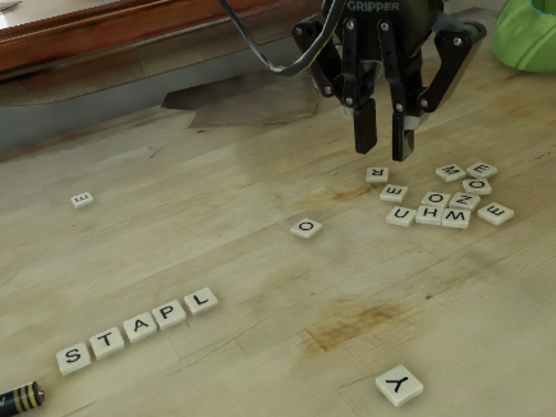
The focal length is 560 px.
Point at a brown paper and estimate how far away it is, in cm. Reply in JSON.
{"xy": [256, 90], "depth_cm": 73.3}
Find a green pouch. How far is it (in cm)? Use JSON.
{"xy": [551, 30], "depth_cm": 62.2}
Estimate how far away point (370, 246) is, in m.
0.416
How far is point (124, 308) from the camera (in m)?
0.395
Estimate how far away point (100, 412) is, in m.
0.319
